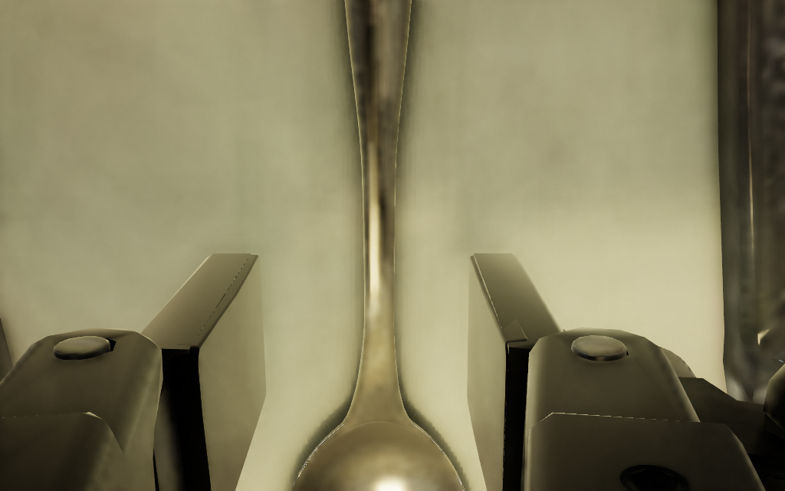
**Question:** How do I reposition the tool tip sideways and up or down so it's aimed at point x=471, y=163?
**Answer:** 18 mm right, 17 mm up

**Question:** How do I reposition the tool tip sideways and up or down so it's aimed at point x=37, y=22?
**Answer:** 57 mm left, 41 mm up

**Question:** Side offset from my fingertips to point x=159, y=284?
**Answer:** 40 mm left

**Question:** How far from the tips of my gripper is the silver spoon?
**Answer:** 54 mm

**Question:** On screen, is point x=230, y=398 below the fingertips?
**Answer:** yes

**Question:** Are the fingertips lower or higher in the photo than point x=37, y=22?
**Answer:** lower

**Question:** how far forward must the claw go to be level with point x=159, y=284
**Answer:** 40 mm

